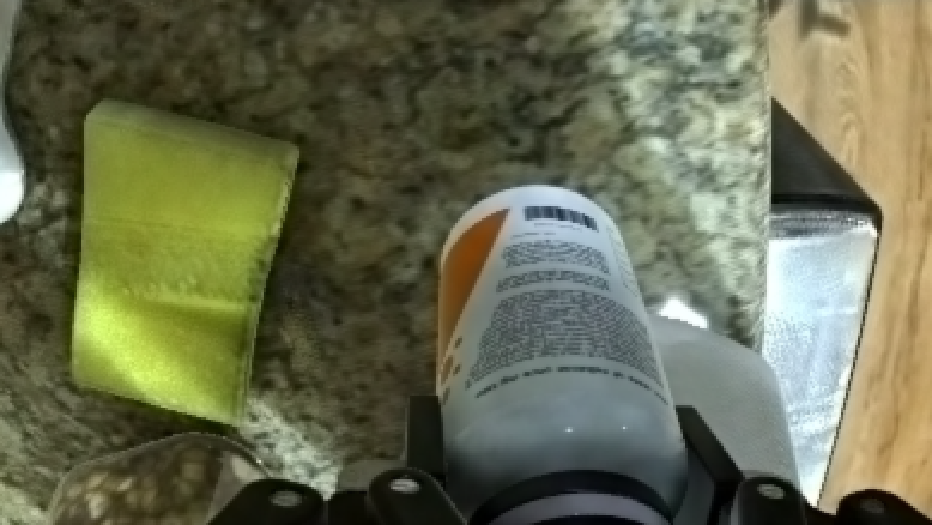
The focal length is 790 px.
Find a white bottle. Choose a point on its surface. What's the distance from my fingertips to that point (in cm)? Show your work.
Where the fingertips would meet: pixel (548, 434), depth ~ 17.3 cm
White bottle: pixel (528, 413), depth ~ 13.6 cm
Ahead = object depth - fingertip depth = 13.6 - 17.3 = -3.7 cm
Right of the fingertips ~ -1.0 cm
Down from the fingertips ~ -0.9 cm
Distance = sqrt(ahead**2 + right**2 + down**2) = sqrt((-3.7)**2 + (-1.0)**2 + (-0.9)**2) = 3.9 cm
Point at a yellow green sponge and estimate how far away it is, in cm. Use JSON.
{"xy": [190, 339], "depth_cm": 27.6}
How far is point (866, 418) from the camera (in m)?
1.62
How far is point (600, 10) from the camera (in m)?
0.22
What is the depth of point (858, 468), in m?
1.73
